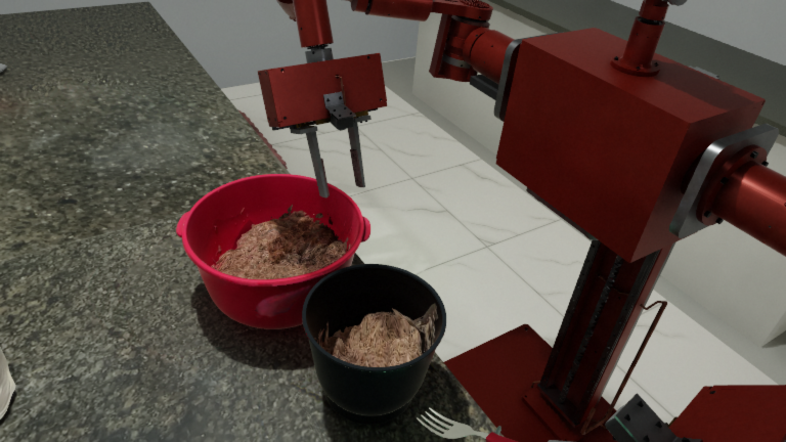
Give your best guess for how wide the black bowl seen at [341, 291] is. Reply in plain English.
My estimate is 189 millimetres.

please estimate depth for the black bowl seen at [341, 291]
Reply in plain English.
Approximately 865 millimetres.

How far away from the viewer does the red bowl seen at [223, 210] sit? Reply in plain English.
The red bowl seen at [223, 210] sits about 1027 millimetres away.

